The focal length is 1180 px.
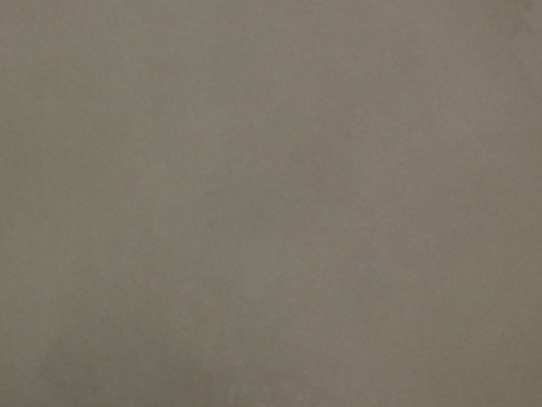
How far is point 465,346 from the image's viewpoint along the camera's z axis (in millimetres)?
300

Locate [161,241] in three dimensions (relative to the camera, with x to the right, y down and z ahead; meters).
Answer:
(-0.025, 0.009, 0.269)

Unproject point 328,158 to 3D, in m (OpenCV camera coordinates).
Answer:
(0.013, -0.010, 0.270)

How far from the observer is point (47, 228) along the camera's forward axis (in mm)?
262

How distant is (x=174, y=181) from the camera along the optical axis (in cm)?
26.4

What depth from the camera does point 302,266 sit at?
28.0cm

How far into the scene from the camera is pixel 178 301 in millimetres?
277

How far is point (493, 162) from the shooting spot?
0.279 meters

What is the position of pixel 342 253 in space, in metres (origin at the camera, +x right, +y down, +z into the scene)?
(0.017, 0.012, 0.281)

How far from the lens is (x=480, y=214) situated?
285 millimetres

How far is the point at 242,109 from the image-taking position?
26.0 centimetres

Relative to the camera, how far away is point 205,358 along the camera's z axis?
285 mm

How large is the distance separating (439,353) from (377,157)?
0.058m
